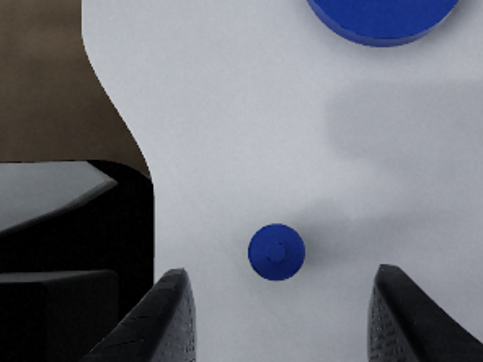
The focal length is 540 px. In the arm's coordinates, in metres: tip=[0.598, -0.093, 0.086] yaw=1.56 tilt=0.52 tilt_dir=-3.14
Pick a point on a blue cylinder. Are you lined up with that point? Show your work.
Blue cylinder: at (281, 260)
Going straight down, the gripper lands at: (283, 284)
Gap right in the image ≈ -0.001 m
Gap up in the image ≈ 0.010 m
Image right, in the arm's axes = (cos(yaw), sin(yaw)) = (cos(1.56), sin(1.56)) = (0.011, 1.000)
Image up, in the arm's axes = (-sin(yaw), cos(yaw)) = (-1.000, 0.011)
Move = gap right × image right + gap up × image up = -0.001 × (0.011, 1.000) + 0.010 × (-1.000, 0.011) = (-0.010, -0.001) m
New position = tip + move = (0.598, -0.093) + (-0.010, -0.001) = (0.588, -0.094) m
Length of the move = √((-0.010)² + (-0.001)²) = 0.010 m
Lined up (within 0.02 m)? 0.010 < 0.02, so yes
